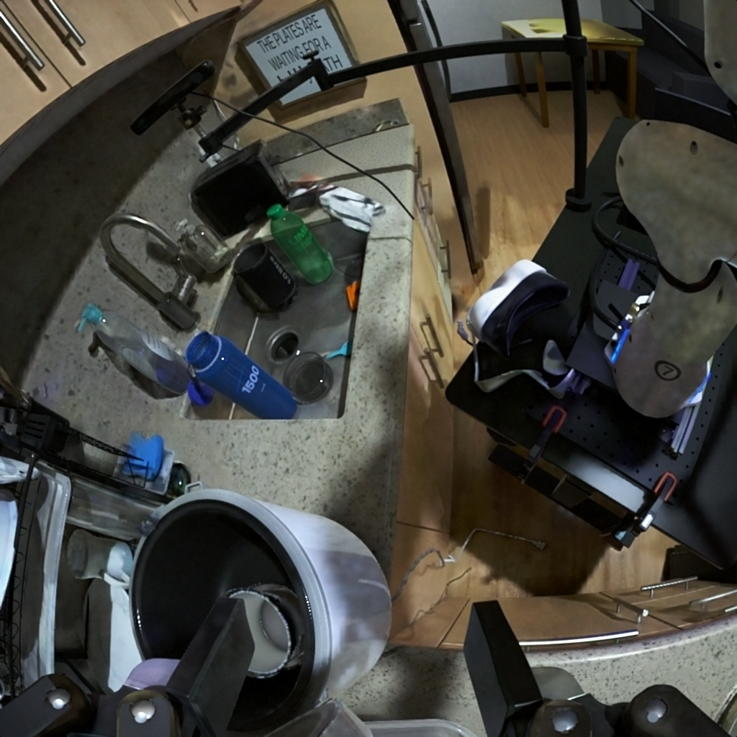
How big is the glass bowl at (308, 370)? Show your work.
Actual size: about 10.6 cm
Edge pixels: (290, 395), (325, 360)
Apparent size = sqrt((325 - 290)^2 + (395 - 360)^2) = 49 px
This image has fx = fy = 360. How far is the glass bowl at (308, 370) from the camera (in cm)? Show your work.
Depth = focal length * actual size / apparent size = 360 * 10.6 / 49 = 77.9 cm
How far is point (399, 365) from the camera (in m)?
0.56
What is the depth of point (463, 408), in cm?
58.6
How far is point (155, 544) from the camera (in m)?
0.32
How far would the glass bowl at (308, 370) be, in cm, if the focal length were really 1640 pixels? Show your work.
Depth = focal length * actual size / apparent size = 1640 * 10.6 / 49 = 354.8 cm
